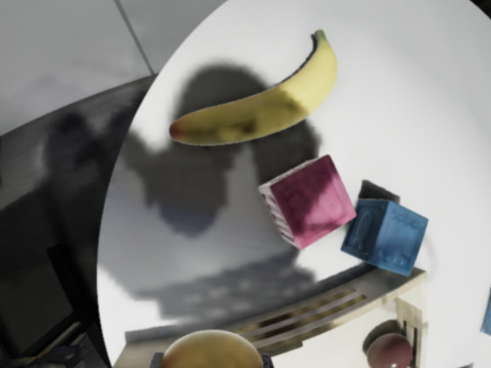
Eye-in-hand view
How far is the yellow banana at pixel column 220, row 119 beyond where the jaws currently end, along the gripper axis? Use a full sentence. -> The remaining forward travel before the fingers are even with the yellow banana is 6 centimetres.
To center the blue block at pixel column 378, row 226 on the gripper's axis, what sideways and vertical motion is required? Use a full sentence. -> The gripper is lined up with the blue block at pixel column 378, row 226 once it moves 13 centimetres right and 8 centimetres up.
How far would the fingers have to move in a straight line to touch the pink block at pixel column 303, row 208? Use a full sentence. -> From the end effector fingertips to the pink block at pixel column 303, row 208 it is 12 centimetres.
